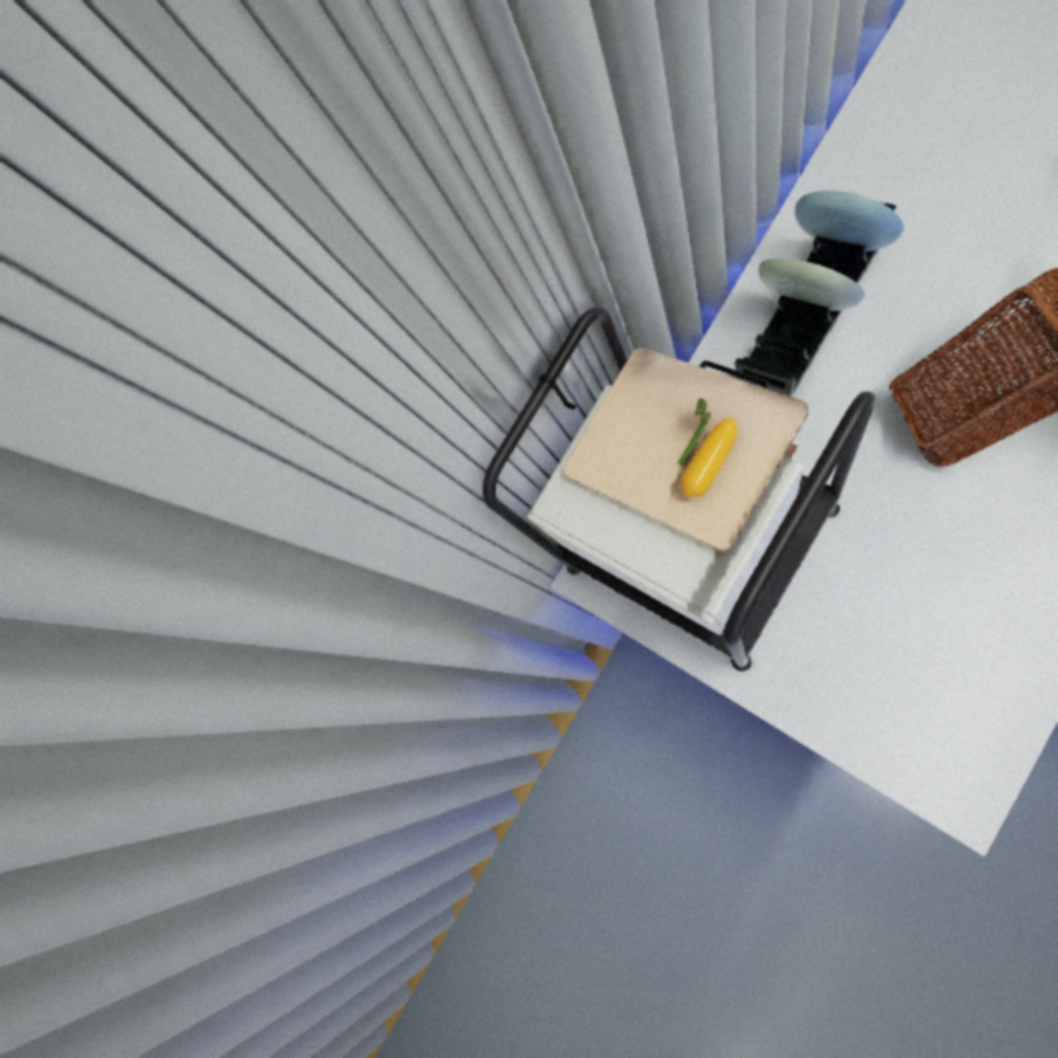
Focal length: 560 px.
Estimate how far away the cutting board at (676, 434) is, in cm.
82.8
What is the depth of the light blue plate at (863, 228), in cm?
95.7
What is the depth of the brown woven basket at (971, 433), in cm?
85.0
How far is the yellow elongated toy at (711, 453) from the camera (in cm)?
76.5
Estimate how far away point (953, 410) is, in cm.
88.5
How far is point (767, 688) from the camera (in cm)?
97.4
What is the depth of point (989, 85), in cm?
112.0
